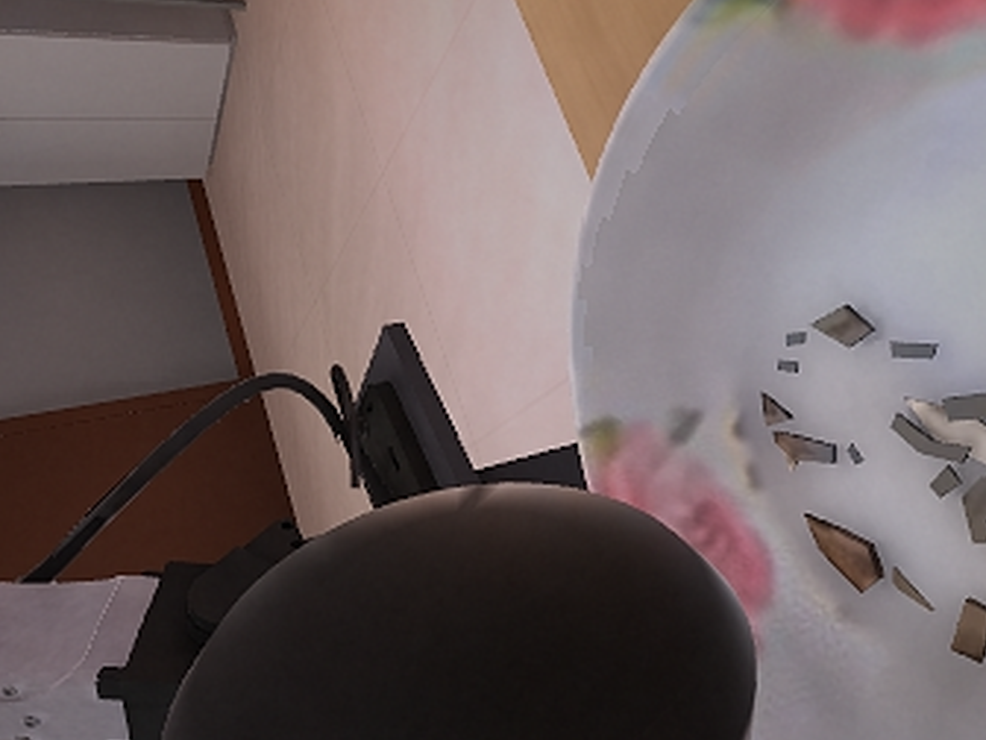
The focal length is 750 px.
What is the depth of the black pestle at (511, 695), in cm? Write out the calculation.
Real size ≈ 4.4 cm
Edge pixels: (176, 695), (757, 695)
Size in pixels = 757 − 176 = 581 px
Depth = focal length × real size ÷ size in pixels = 750 × 4.4 ÷ 581 = 5.7 cm
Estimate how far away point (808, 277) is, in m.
0.183
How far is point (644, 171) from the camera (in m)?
0.190
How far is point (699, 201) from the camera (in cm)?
18.9
